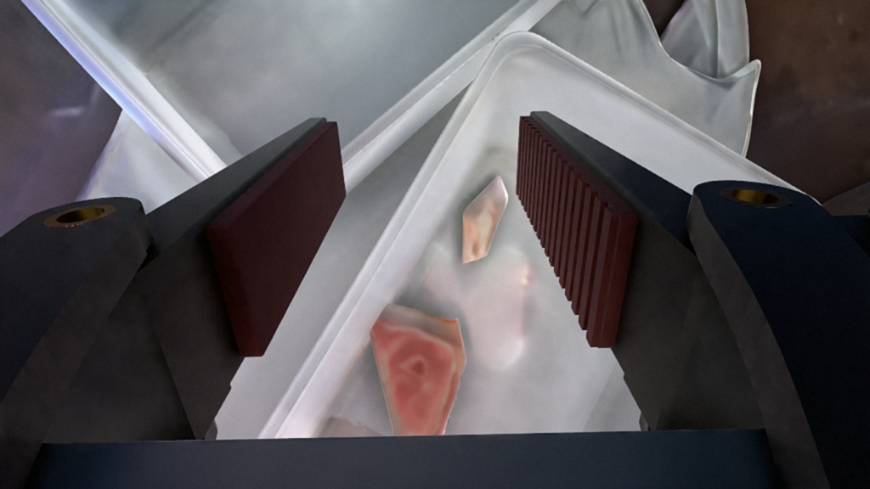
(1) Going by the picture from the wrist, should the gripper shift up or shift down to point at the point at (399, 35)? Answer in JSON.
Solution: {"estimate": "up"}
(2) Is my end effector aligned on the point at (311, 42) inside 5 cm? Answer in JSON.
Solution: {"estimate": false}
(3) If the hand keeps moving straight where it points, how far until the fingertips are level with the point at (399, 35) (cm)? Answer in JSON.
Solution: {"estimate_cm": 25.3}
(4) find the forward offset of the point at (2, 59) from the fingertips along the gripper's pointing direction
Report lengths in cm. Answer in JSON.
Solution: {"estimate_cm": 21.3}
